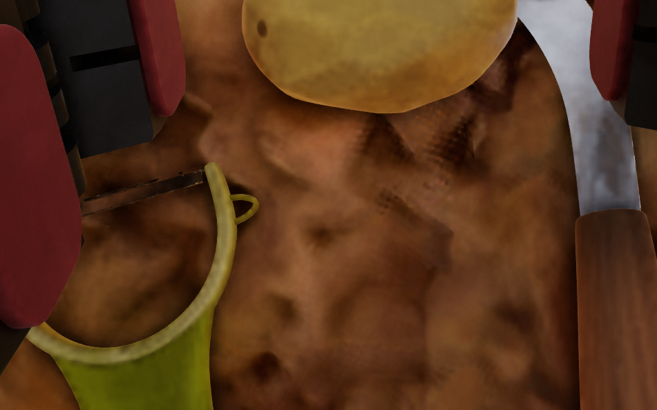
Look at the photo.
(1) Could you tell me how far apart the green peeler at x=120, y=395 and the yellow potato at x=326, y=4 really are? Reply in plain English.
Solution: Roughly 3.9in in a straight line.
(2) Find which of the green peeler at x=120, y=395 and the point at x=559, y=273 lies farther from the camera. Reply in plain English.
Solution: The point at x=559, y=273 sits farther back.
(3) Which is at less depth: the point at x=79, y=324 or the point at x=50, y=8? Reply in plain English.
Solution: It looks like the point at x=50, y=8 is nearer.
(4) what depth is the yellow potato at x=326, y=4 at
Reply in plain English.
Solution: It's roughly 5.8in from the lens.
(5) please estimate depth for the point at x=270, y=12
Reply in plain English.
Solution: It's about 6.0in away.
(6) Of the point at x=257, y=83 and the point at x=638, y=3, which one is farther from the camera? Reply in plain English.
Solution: The point at x=257, y=83 lies farther out.
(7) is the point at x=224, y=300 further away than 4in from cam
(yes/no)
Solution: Yes.
